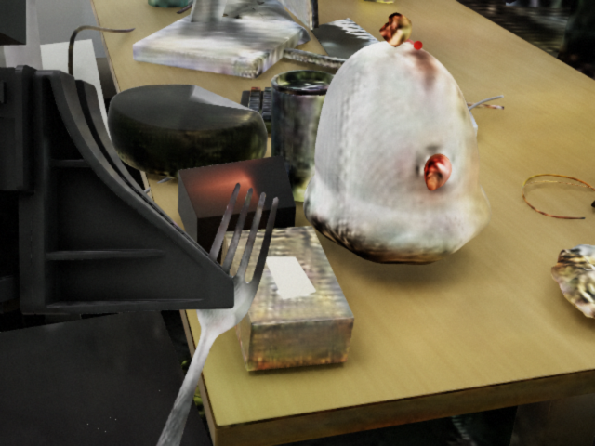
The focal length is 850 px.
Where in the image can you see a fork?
(174, 426)

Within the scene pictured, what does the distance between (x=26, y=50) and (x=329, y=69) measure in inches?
19.06

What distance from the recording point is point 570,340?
746 mm

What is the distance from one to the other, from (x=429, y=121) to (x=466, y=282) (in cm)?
16.4

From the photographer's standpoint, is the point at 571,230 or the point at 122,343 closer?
the point at 122,343

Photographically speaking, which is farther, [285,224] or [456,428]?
[456,428]

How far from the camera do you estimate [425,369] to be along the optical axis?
27.61 inches

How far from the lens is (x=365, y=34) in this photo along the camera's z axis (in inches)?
62.90

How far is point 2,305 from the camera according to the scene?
35.0 centimetres

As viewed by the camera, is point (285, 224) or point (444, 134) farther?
point (285, 224)

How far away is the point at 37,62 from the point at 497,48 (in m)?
0.83

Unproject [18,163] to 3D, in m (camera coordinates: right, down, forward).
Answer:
(-0.111, -0.024, 0.339)

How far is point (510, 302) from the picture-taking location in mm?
798

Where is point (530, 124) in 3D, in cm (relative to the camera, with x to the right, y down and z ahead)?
(33.4, -14.2, 122.4)

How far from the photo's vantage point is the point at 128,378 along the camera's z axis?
71.6 centimetres

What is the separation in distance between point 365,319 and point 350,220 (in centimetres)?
9.9

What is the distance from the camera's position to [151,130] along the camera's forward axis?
3.234 ft

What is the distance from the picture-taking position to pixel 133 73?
1.36 metres
